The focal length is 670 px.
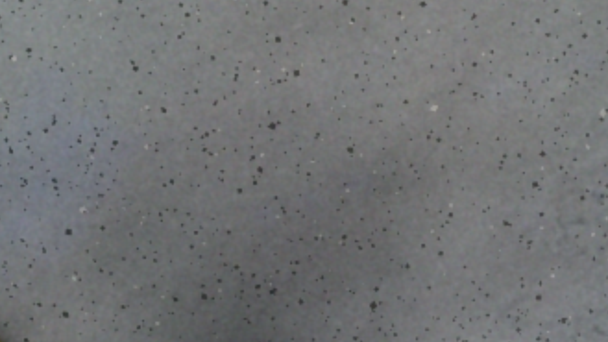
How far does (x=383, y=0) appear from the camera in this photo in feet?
0.735

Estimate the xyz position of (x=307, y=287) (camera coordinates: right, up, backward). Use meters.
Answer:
(0.002, -0.041, -0.234)

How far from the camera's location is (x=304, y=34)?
0.744 feet

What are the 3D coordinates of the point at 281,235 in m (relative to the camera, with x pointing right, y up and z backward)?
(-0.007, -0.023, -0.233)

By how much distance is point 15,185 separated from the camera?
23.8 cm

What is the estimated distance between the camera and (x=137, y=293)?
0.782ft

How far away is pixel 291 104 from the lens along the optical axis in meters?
0.229

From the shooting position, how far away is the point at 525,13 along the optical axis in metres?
0.221

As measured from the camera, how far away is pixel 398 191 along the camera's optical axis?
0.750 ft

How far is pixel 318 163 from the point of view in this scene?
230 mm

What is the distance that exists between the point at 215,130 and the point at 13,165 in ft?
0.231

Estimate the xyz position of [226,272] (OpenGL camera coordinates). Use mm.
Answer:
(-27, -36, -235)

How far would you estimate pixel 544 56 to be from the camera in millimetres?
221
